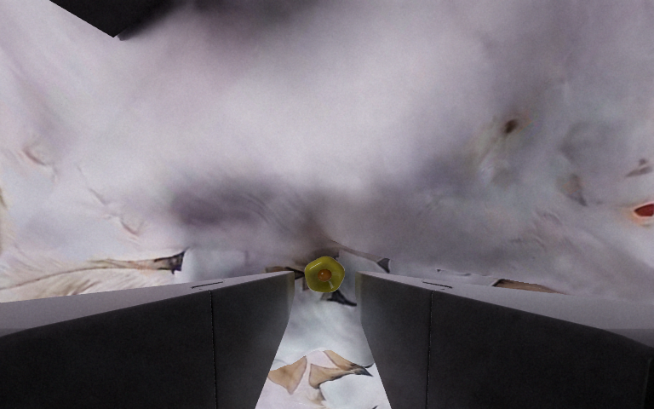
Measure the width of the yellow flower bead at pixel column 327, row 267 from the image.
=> approx. 1.8 centimetres
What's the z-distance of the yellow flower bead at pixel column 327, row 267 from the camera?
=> approx. 8.8 centimetres
